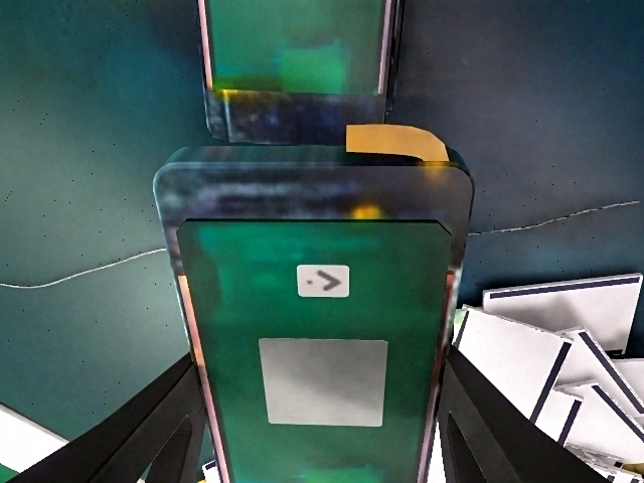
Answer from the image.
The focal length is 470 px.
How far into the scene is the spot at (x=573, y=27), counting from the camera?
14.9 cm

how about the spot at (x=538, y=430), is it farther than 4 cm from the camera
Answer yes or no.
Yes

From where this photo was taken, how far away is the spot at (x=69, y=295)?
22.2 cm

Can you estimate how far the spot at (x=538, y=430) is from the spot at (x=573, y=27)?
13.3 cm

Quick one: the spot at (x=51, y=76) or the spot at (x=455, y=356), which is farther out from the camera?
The spot at (x=51, y=76)

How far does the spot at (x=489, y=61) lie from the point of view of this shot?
15.6 cm

